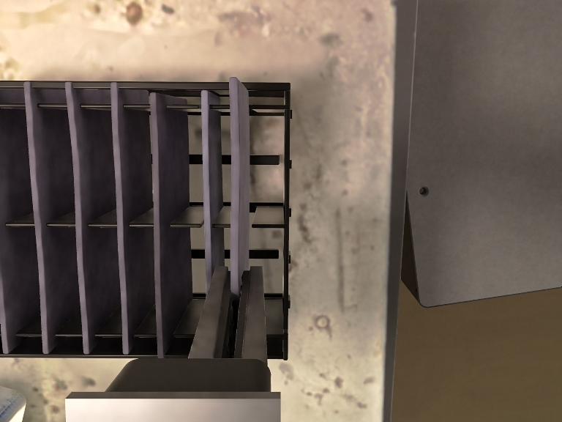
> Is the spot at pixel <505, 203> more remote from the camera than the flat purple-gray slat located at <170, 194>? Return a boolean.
true
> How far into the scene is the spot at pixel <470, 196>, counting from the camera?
59.6 cm
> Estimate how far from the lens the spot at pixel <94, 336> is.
20.5 cm
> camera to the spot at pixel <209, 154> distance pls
19.0 cm
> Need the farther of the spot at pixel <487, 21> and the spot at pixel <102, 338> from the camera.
the spot at pixel <487, 21>
